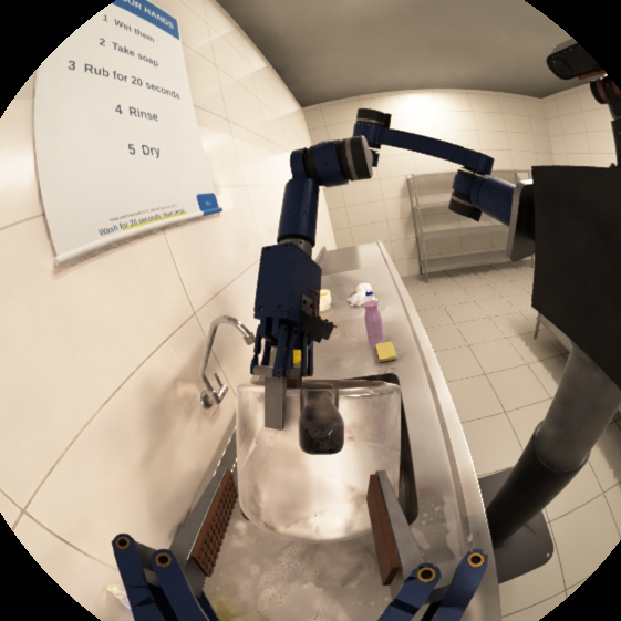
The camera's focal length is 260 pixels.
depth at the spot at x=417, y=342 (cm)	89.4
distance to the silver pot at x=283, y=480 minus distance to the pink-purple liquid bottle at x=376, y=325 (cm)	-67.0
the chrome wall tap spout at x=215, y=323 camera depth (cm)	46.4
